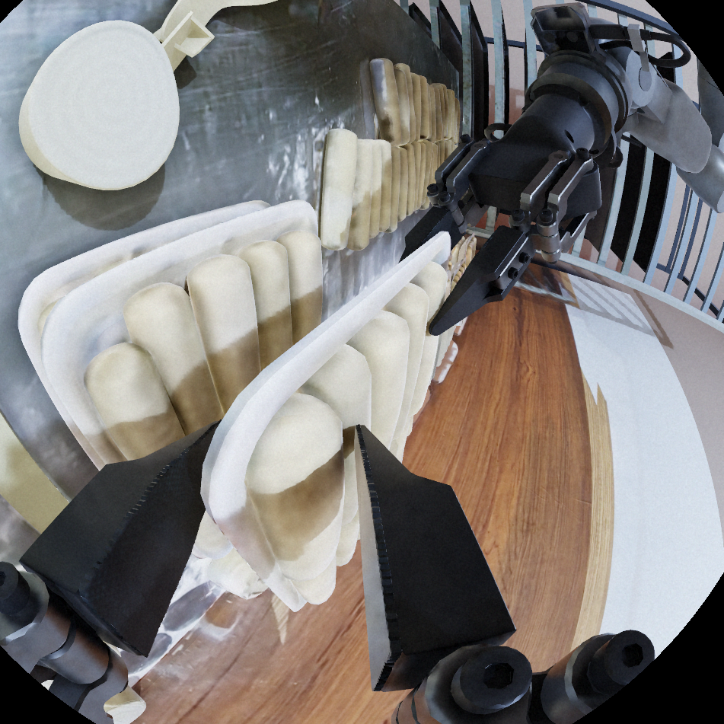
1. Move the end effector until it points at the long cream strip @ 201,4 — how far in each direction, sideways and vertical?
Left by 5.1 centimetres, up by 17.5 centimetres
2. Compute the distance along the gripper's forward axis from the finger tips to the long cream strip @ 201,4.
4.3 centimetres
